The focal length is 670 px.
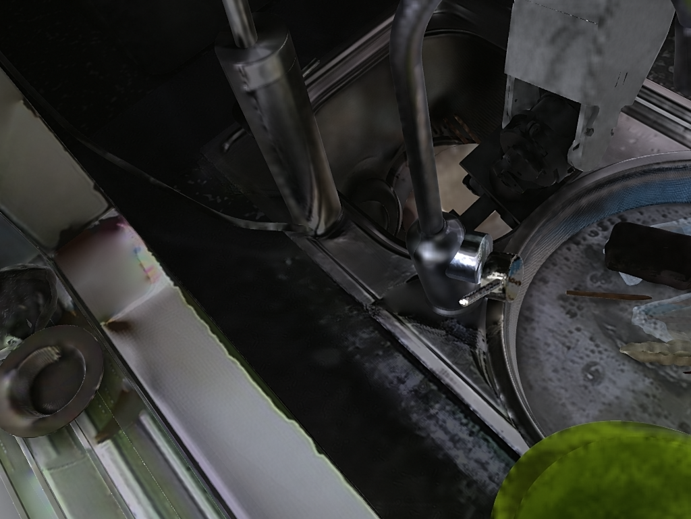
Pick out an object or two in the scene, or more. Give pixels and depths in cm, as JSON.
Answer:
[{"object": "dark brown sponge", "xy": [639, 251], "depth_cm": 60.1}, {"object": "cable", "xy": [142, 174], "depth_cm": 65.8}, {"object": "beige wavy strip", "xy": [645, 351], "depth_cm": 55.9}, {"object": "mixer lever", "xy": [496, 275], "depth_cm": 52.0}, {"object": "sink strainer", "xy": [73, 366], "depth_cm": 44.2}]

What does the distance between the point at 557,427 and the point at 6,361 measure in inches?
16.32

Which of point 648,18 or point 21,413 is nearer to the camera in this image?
point 21,413

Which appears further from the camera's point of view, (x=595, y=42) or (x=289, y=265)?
(x=289, y=265)

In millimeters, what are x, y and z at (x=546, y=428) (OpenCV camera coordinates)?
(164, 137, 548)

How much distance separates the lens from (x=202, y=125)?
0.77 metres

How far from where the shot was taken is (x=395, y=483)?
513 mm

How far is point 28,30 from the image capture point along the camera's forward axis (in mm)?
944

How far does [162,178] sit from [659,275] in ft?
1.67

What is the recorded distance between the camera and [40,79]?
87.8 centimetres

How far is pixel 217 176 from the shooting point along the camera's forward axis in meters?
0.72

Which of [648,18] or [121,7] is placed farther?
[121,7]

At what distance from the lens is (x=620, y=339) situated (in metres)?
0.58

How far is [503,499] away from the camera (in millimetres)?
413

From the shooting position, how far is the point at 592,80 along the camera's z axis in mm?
503

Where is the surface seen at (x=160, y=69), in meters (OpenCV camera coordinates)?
(-0.225, -0.231, 0.816)

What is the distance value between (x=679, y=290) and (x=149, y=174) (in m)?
0.55

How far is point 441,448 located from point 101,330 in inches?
10.59
